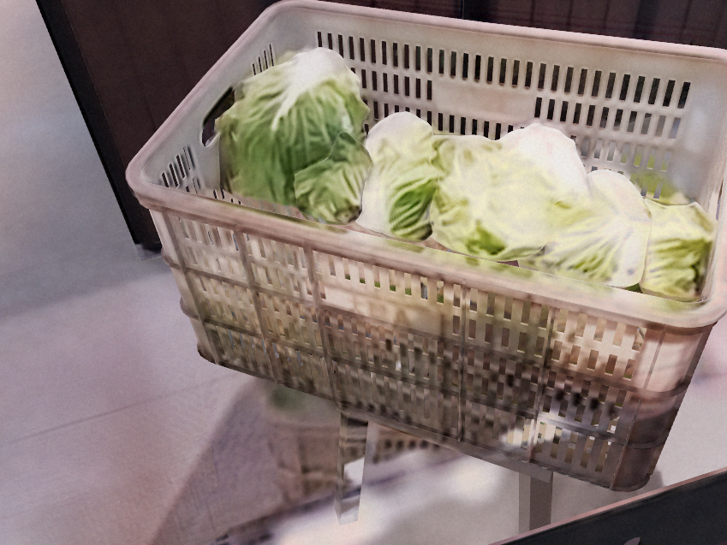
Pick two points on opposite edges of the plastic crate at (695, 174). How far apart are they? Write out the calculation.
True size ≈ 52.1 cm
Edge pixels: (406, 425), (455, 18)
Size in pixels = √((455 − 406)² + (425 − 18)²) = 410 px
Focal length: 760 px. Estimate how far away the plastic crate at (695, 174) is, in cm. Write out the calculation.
Distance from the camera = focal length × true size / size in pixels = 760 × 52.1 / 410 = 96.6 cm
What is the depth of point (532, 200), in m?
0.803
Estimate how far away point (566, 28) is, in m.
1.598
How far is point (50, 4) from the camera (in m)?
1.274
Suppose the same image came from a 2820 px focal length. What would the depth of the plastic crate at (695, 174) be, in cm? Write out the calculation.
Distance from the camera = focal length × true size / size in pixels = 2820 × 52.1 / 410 = 358.3 cm
